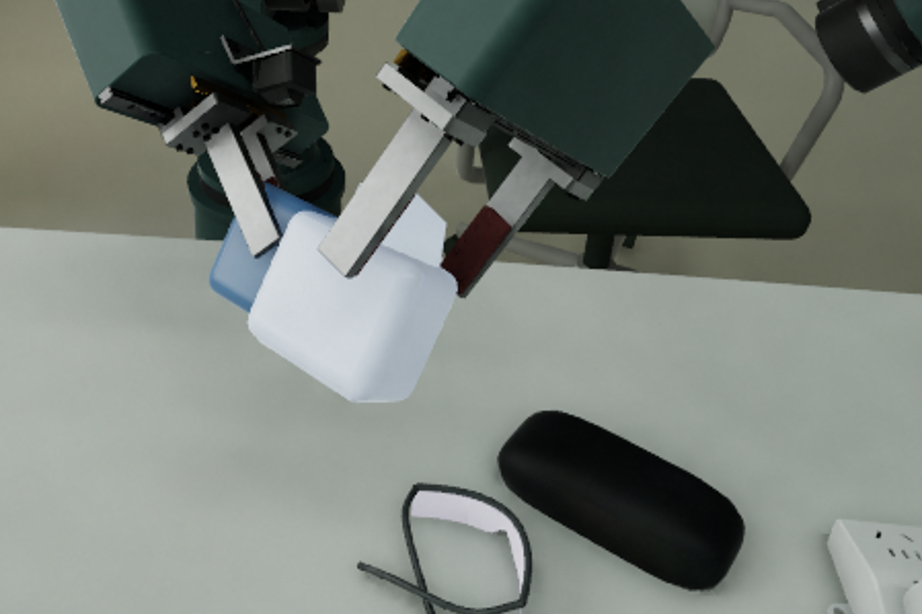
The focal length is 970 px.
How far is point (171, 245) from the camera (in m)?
0.742
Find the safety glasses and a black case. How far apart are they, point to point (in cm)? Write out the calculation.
Safety glasses: pixel (432, 495), depth ≈ 51.9 cm
Black case: pixel (633, 491), depth ≈ 50.4 cm
Gap across the image ≈ 10.4 cm
Depth gap = 51.9 − 50.4 = 1.5 cm
Straight-line distance = √(gap across the image² + depth gap²) = √(10.4² + 1.5²) = 10.5 cm
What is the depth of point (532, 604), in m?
0.484
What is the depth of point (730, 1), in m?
1.699
